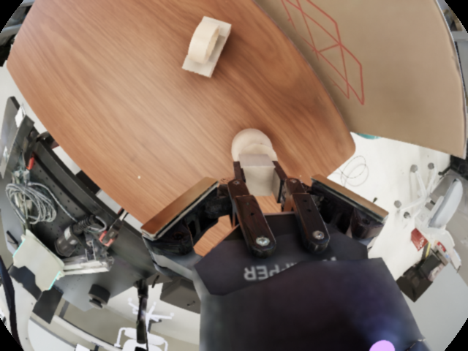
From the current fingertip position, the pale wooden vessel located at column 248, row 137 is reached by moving 0 centimetres left, 2 centimetres up and 4 centimetres forward.
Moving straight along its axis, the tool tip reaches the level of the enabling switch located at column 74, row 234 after 7 centimetres.
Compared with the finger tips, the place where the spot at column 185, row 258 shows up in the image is lower.
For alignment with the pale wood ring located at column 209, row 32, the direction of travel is left.
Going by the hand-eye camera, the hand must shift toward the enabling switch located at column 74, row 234 down.
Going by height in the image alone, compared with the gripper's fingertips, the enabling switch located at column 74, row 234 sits lower.
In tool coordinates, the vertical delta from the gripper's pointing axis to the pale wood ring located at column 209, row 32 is 12 centimetres up.
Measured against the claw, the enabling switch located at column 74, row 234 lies left.
